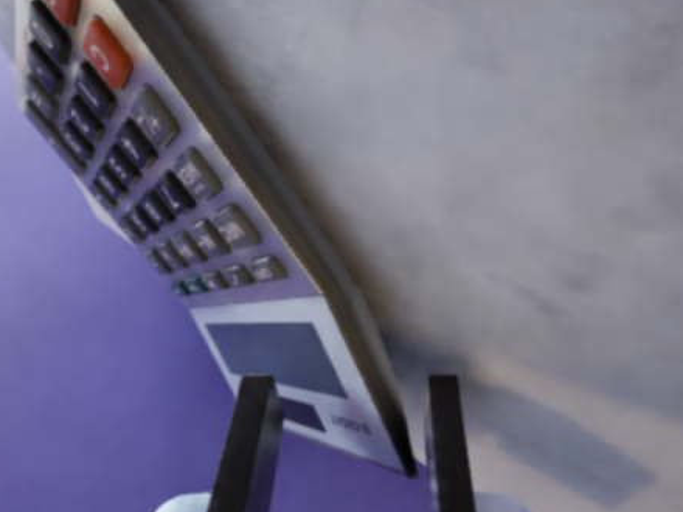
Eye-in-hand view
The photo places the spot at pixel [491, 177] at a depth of 6.9 cm.
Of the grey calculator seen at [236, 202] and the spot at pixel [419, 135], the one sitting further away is the grey calculator seen at [236, 202].
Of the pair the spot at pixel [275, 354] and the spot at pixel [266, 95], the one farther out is the spot at pixel [275, 354].
